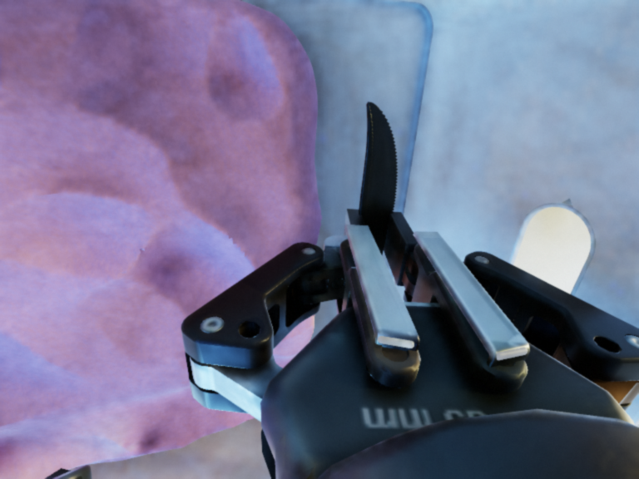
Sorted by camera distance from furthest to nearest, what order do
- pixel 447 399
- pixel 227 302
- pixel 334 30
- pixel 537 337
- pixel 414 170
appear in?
1. pixel 414 170
2. pixel 334 30
3. pixel 537 337
4. pixel 227 302
5. pixel 447 399

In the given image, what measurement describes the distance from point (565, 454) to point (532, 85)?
0.485 ft

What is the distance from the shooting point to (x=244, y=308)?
0.09 metres

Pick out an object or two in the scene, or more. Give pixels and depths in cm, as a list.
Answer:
- black plastic knife (374,215): 16.1 cm

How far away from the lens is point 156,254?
0.435ft

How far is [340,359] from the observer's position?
0.259ft

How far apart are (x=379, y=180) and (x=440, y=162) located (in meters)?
0.06

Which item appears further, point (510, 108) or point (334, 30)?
point (334, 30)

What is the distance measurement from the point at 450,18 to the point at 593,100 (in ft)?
0.30

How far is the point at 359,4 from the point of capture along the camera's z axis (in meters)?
0.17

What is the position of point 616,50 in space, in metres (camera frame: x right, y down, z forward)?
(0.100, -0.064, 0.108)

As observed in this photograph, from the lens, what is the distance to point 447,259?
4.11 inches

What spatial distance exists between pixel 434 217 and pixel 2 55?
200mm

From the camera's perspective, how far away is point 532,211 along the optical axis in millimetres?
143

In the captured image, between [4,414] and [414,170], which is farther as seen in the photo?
[414,170]

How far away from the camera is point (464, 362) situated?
0.263ft

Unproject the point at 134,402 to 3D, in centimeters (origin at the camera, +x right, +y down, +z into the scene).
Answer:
(-9.3, 8.2, 16.1)

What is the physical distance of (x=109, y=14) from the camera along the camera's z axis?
0.10 meters
